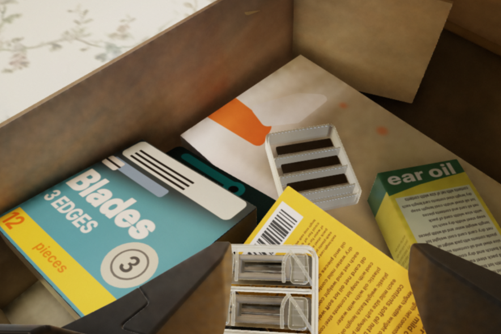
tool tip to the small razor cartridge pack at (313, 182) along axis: 11 cm
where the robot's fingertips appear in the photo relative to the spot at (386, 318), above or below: above
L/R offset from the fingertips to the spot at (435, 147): right: 8 cm
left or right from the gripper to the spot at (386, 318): right
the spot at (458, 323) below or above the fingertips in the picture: below
